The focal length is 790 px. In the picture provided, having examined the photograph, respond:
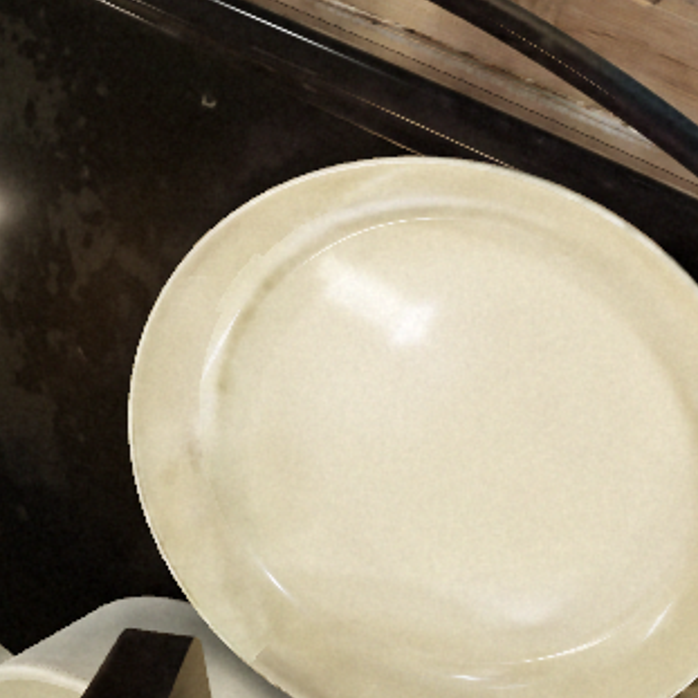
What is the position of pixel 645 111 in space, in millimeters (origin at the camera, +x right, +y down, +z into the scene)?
(149, -117, 365)

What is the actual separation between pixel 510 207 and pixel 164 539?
0.774ft

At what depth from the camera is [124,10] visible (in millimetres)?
391

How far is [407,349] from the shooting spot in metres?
0.360

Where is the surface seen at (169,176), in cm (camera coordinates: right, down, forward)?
(-9.6, -8.8, 40.5)

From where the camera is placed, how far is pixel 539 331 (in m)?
0.335

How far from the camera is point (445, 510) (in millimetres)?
377

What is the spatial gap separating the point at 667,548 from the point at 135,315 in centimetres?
30.1

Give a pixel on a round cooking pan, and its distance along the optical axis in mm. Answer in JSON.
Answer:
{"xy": [452, 443], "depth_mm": 365}

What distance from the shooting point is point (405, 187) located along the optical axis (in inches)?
13.01

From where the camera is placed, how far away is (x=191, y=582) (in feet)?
1.301

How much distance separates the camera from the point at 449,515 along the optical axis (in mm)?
376

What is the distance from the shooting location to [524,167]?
32.7 cm
